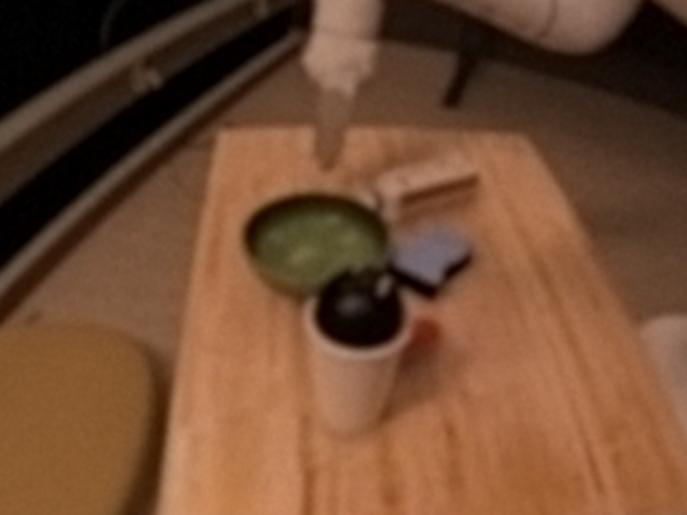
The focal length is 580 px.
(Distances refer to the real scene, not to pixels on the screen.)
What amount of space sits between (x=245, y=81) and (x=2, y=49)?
3.801 ft

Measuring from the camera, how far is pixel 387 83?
8.132 feet

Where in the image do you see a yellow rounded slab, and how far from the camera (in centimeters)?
(73,478), 87.0 centimeters

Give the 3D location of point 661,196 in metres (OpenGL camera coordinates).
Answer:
(1.166, 0.266, -1.942)

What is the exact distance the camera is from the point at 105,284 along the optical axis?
4.639 feet

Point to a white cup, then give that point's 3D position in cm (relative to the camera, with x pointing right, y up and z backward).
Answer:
[338, 394], at (-0.4, -12.6, -52.6)

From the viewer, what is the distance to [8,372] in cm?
104.9

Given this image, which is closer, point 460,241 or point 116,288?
point 460,241

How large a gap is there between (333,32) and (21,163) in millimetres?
958

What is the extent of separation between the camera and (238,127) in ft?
6.861

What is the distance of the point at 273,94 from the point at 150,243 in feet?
3.411

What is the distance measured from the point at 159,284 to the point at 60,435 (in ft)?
1.792

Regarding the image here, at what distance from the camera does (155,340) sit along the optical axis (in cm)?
127.2

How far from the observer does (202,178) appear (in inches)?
71.39

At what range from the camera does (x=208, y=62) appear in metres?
2.046

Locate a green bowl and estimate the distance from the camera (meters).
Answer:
(294, 243), 0.784 meters

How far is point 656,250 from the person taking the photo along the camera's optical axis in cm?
167.3

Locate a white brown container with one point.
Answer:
[400,193]

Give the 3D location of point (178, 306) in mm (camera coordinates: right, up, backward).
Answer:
(-396, -113, -1360)
